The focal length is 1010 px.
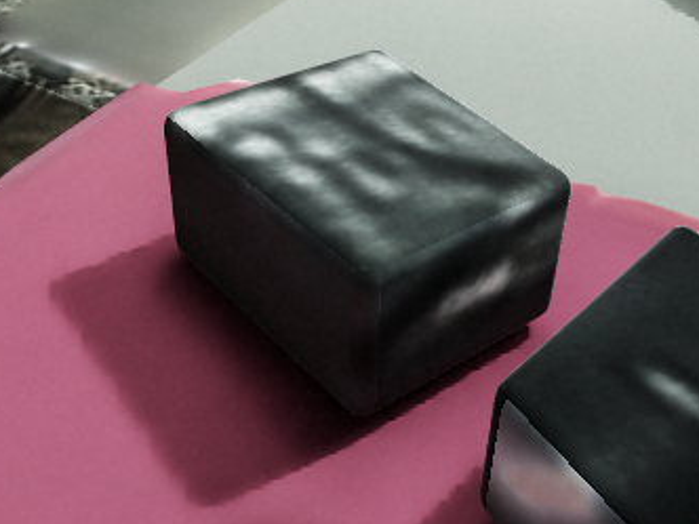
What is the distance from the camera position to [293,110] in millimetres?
197

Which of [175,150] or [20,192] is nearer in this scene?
[175,150]

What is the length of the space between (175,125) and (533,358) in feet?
0.282

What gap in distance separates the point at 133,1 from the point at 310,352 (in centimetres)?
95.6

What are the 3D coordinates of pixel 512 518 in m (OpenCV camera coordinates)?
(0.024, 0.038, 0.148)

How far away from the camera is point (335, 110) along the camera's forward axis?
0.646 feet

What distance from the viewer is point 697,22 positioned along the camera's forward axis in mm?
339

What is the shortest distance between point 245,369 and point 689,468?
89mm

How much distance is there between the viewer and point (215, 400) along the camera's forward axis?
184 millimetres

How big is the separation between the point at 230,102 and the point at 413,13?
0.149 m

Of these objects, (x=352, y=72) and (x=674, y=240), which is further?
(x=352, y=72)

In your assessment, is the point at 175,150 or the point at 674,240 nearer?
the point at 674,240

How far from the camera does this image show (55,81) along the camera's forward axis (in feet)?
3.156

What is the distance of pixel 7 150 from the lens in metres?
1.025

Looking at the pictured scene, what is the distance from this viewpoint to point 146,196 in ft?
0.762

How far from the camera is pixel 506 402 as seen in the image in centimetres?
14.1

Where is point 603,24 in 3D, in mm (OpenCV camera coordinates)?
(86, -81, 333)
